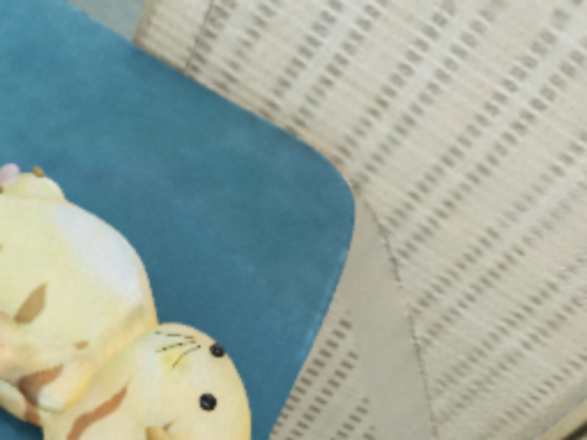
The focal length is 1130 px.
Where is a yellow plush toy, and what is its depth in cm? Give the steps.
Location: (178, 436)
Edges: (6, 409), (144, 272)
Apparent size = sqrt((144 - 6)^2 + (409 - 272)^2) = 194 px
True size ≈ 10.3 cm
Distance from the camera = focal length * true size / apparent size = 1130 * 10.3 / 194 = 60.0 cm
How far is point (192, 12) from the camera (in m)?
0.797
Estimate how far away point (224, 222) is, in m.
0.776
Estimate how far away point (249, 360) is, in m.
0.724
